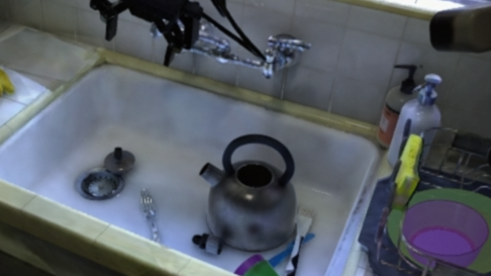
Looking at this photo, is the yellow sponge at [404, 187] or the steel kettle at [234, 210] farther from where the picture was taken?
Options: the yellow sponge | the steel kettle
the steel kettle
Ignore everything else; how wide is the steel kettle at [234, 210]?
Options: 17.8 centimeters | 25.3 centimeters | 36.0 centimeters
17.8 centimeters
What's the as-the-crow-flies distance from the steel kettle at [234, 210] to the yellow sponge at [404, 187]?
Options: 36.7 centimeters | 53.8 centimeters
36.7 centimeters
